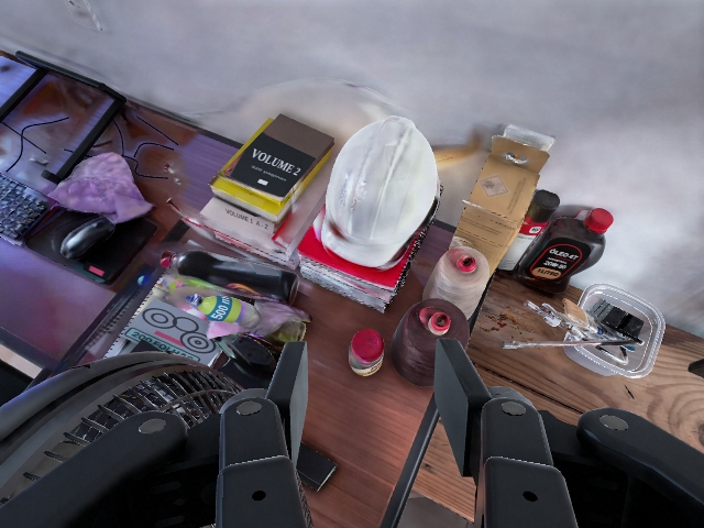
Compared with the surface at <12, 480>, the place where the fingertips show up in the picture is higher.
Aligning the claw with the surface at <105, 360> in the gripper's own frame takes 169 millimetres left and 62 millimetres down.
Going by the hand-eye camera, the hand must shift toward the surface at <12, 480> down.
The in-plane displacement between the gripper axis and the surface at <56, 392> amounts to 169 millimetres left and 59 millimetres down.
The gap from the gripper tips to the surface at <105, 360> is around 222 millimetres.
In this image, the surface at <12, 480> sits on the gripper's left.
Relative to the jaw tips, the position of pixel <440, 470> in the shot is lower.
